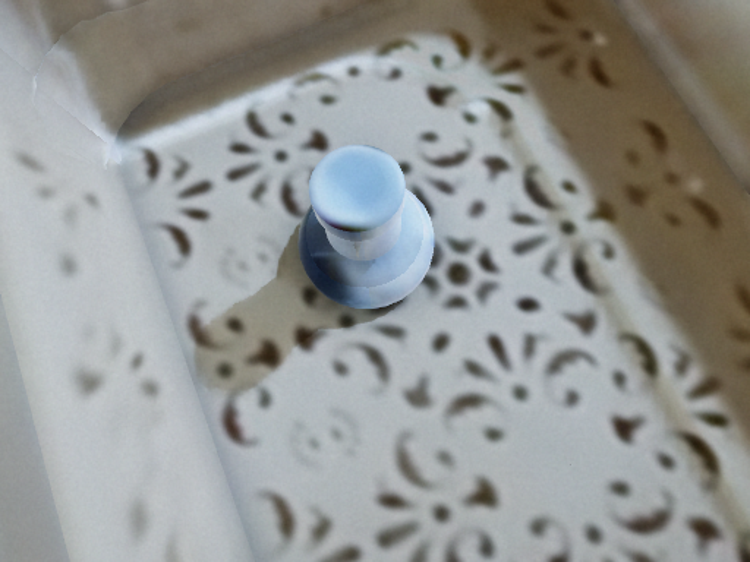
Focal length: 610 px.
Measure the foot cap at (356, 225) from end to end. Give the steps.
Actual size ≈ 3.2 cm
Endpoints: (304, 214), (433, 242)
Apparent size = √((433 - 304)² + (242 - 214)²) = 132 px
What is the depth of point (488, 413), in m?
0.140
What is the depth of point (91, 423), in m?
0.104
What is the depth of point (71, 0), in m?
0.135
